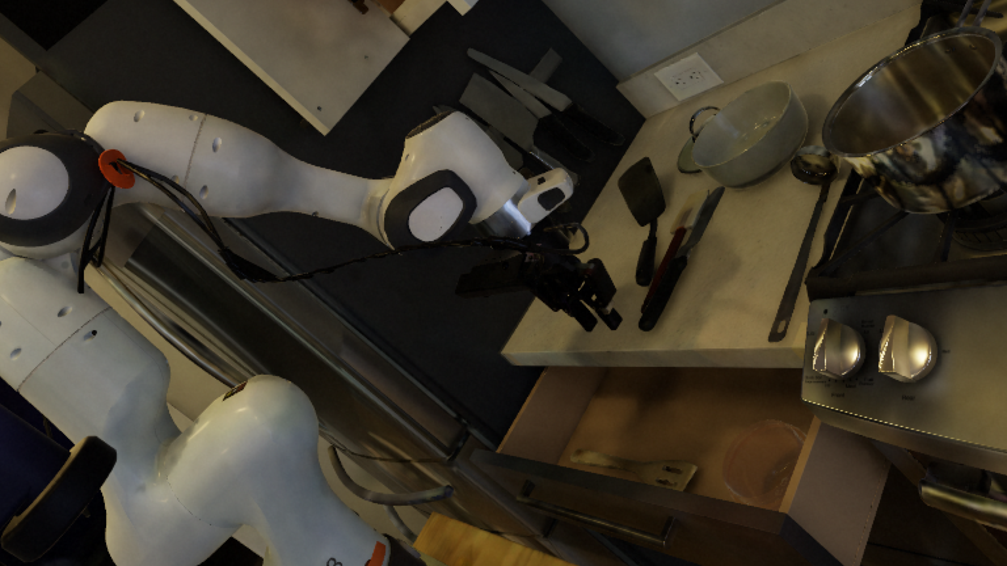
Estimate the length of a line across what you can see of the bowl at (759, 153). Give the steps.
Actual size: about 16.8 cm
Edges: (712, 178), (796, 94)
Size in the image = sqrt((796 - 712)^2 + (178 - 94)^2) = 119 px
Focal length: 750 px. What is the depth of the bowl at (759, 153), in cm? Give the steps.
Depth = focal length * actual size / size in the image = 750 * 16.8 / 119 = 105.9 cm
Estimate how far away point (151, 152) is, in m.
0.768
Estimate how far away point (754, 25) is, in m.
1.317
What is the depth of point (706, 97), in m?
1.493
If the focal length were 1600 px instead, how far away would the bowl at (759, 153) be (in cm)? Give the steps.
Depth = focal length * actual size / size in the image = 1600 * 16.8 / 119 = 225.9 cm
